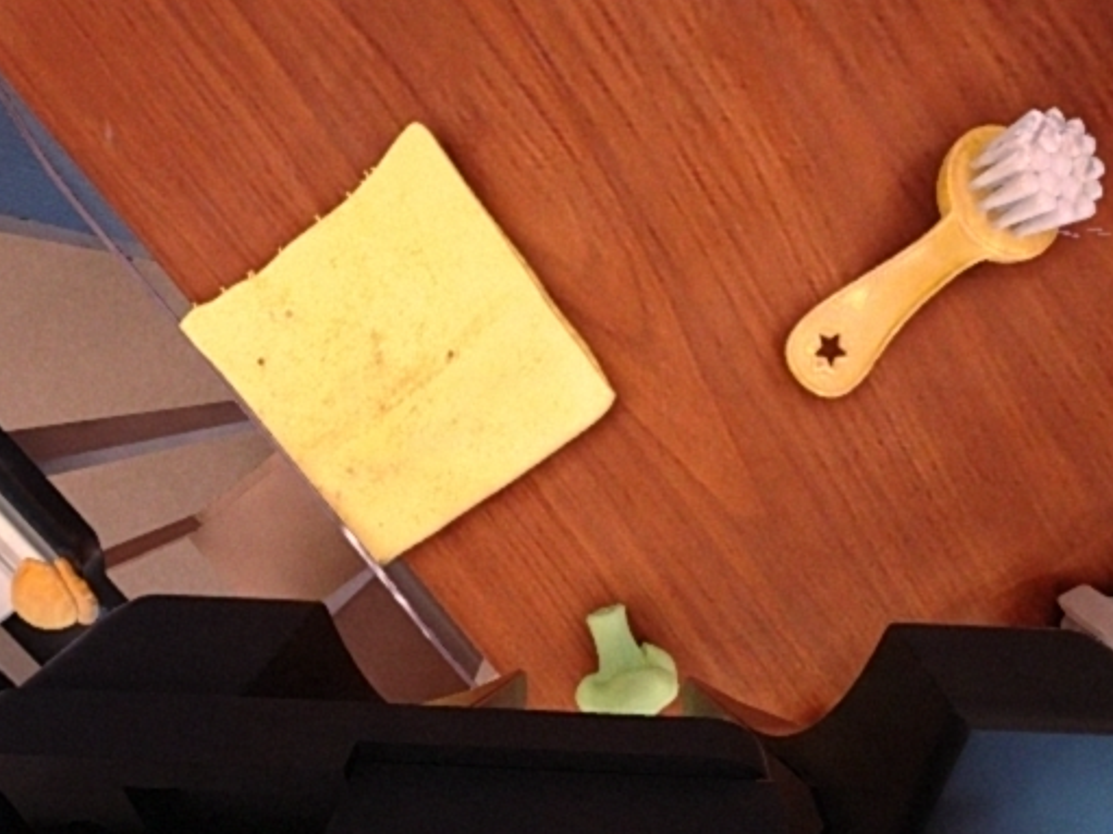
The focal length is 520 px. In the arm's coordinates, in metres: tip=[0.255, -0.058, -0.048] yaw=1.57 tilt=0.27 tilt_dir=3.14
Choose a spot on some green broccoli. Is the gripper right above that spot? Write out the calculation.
Green broccoli: at (626, 682)
Going straight down, the gripper lands at: (606, 632)
Gap right in the image ≈ 0.007 m
Gap up in the image ≈ -0.010 m
Image right, in the arm's axes = (cos(yaw), sin(yaw)) = (cos(1.57), sin(1.57)) = (0.001, 1.000)
Image up, in the arm's axes = (-sin(yaw), cos(yaw)) = (-1.000, 0.001)
Move = gap right · image right + gap up · image up = 0.007 · (0.001, 1.000) + (-0.010) · (-1.000, 0.001) = (0.010, 0.007) m
Target = tip + move = (0.255, -0.058) + (0.010, 0.007) = (0.265, -0.051) m
Length of the move = √(0.010² + 0.007²) = 0.012 m
Lined up (within 0.02 m)? 0.012 < 0.02, so yes
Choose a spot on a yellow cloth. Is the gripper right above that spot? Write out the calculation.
Yellow cloth: at (443, 417)
Going straight down, the gripper lands at: (606, 632)
Gap right in the image ≈ -0.056 m
Gap up in the image ≈ 0.072 m
Image right, in the arm's axes = (cos(yaw), sin(yaw)) = (cos(1.57), sin(1.57)) = (0.001, 1.000)
Image up, in the arm's axes = (-sin(yaw), cos(yaw)) = (-1.000, 0.001)
Move = gap right · image right + gap up · image up = -0.056 · (0.001, 1.000) + 0.072 · (-1.000, 0.001) = (-0.072, -0.056) m
Target = tip + move = (0.255, -0.058) + (-0.072, -0.056) = (0.183, -0.114) m
Length of the move = √((-0.072)² + (-0.056)²) = 0.091 m
Lined up (within 0.02 m)? 0.091 ≥ 0.02, so no
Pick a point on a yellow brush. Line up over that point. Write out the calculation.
Yellow brush: at (996, 210)
Going straight down, the gripper lands at: (606, 632)
Gap right in the image ≈ 0.109 m
Gap up in the image ≈ 0.139 m
Image right, in the arm's axes = (cos(yaw), sin(yaw)) = (cos(1.57), sin(1.57)) = (0.001, 1.000)
Image up, in the arm's axes = (-sin(yaw), cos(yaw)) = (-1.000, 0.001)
Move = gap right · image right + gap up · image up = 0.109 · (0.001, 1.000) + 0.139 · (-1.000, 0.001) = (-0.139, 0.109) m
Target = tip + move = (0.255, -0.058) + (-0.139, 0.109) = (0.116, 0.051) m
Length of the move = √((-0.139)² + 0.109²) = 0.177 m
Lined up before moving (within 0.02 m)? 0.177 ≥ 0.02, so no
